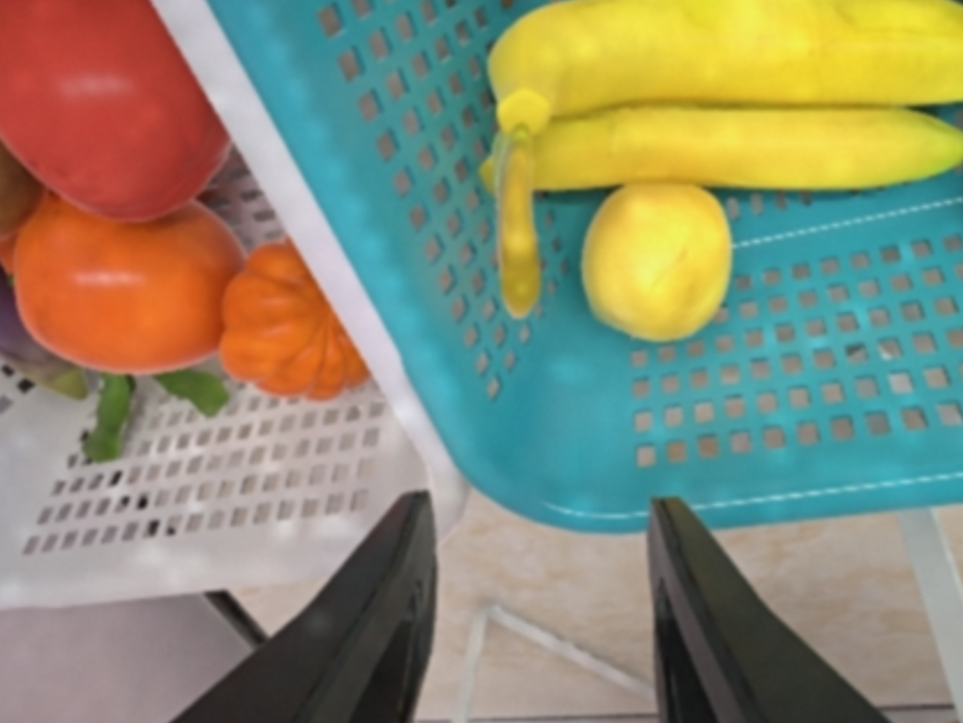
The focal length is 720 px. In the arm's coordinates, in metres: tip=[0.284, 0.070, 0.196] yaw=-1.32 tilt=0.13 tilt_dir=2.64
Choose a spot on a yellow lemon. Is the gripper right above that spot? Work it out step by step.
Yellow lemon: pixel (657, 278)
Going straight down, the gripper lands at: (586, 175)
Error right in the image ~ 0.024 m
Error up in the image ~ -0.027 m
Image right, in the arm's axes = (cos(yaw), sin(yaw)) = (cos(-1.32), sin(-1.32)) = (0.248, -0.969)
Image up, in the arm's axes = (-sin(yaw), cos(yaw)) = (0.969, 0.248)
Move = error right * image right + error up * image up = 0.024 * (0.248, -0.969) + (-0.027) * (0.969, 0.248) = (-0.020, -0.030) m
Goal = tip + move = (0.284, 0.070) + (-0.020, -0.030) = (0.264, 0.040) m
Distance to move = sqrt((-0.020)**2 + (-0.030)**2) = 0.036 m
Lined up (within 0.02 m)? 0.036 >= 0.02, so no
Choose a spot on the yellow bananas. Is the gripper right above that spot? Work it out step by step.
Yellow bananas: pixel (825, 105)
Going straight down, the gripper lands at: (586, 175)
Error right in the image ~ 0.075 m
Error up in the image ~ 0.018 m
Image right, in the arm's axes = (cos(yaw), sin(yaw)) = (cos(-1.32), sin(-1.32)) = (0.248, -0.969)
Image up, in the arm's axes = (-sin(yaw), cos(yaw)) = (0.969, 0.248)
Move = error right * image right + error up * image up = 0.075 * (0.248, -0.969) + 0.018 * (0.969, 0.248) = (0.036, -0.068) m
Goal = tip + move = (0.284, 0.070) + (0.036, -0.068) = (0.320, 0.002) m
Distance to move = sqrt(0.036**2 + (-0.068)**2) = 0.077 m
Lined up (within 0.02 m)? 0.077 >= 0.02, so no
